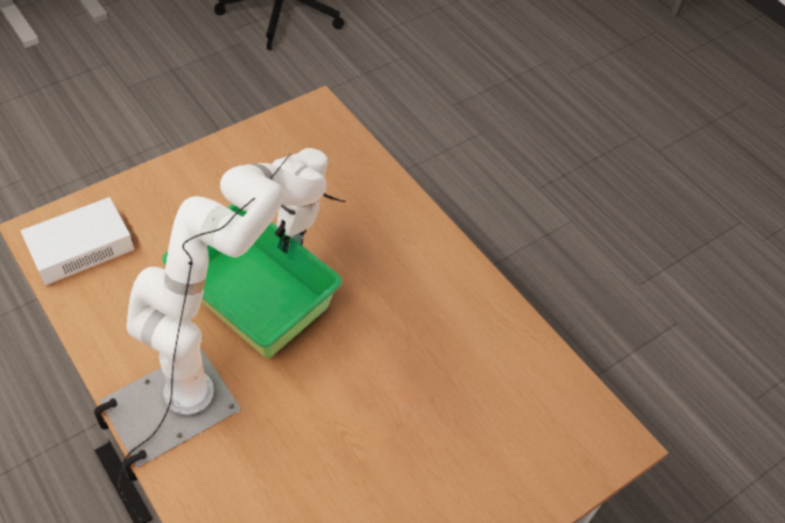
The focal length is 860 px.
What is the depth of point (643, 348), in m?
3.23
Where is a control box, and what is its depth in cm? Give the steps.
Location: (72, 244)
Endpoints: (32, 258), (123, 222)
Size in pixels = sqrt((123 - 32)^2 + (258 - 222)^2) = 98 px
Actual size: about 26.1 cm
Depth = focal length * actual size / size in pixels = 860 * 26.1 / 98 = 229.0 cm
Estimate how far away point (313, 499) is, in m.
2.07
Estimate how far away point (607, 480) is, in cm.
213.1
